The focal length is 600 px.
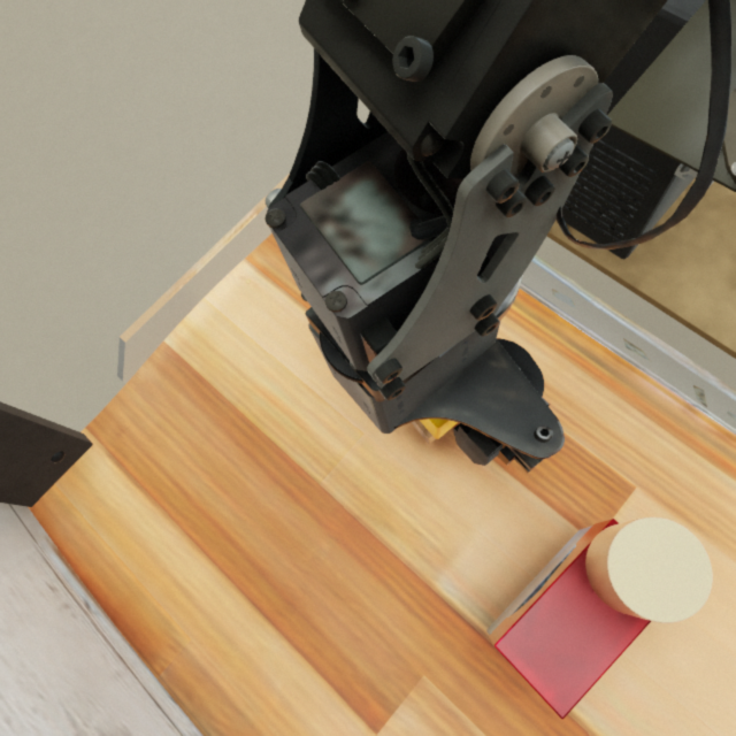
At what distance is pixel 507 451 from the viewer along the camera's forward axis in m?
0.199

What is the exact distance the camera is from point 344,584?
0.267 meters

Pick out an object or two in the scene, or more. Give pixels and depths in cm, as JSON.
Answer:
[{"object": "red arch", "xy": [570, 621], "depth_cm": 19.9}, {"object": "plain wooden cylinder", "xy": [668, 554], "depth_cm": 17.5}]

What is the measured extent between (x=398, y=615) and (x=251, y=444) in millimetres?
104

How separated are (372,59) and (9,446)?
0.244 metres

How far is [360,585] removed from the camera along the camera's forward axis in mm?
266

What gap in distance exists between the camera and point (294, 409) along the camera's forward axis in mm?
296

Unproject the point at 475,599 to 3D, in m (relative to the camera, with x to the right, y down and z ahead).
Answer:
(0.046, 0.100, 0.259)

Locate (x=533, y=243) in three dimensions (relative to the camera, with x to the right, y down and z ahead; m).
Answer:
(0.030, -0.023, 0.110)

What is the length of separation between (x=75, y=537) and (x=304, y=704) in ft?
0.438

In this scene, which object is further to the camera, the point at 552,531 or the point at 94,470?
the point at 94,470

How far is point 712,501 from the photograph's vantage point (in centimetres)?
26.0

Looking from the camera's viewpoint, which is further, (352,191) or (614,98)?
(614,98)

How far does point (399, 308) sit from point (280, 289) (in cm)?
20.9

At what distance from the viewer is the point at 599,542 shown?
192 millimetres

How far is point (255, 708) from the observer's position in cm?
25.5

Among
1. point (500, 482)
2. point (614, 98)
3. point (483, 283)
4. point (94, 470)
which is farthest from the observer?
point (614, 98)

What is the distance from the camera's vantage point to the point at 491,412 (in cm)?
18.2
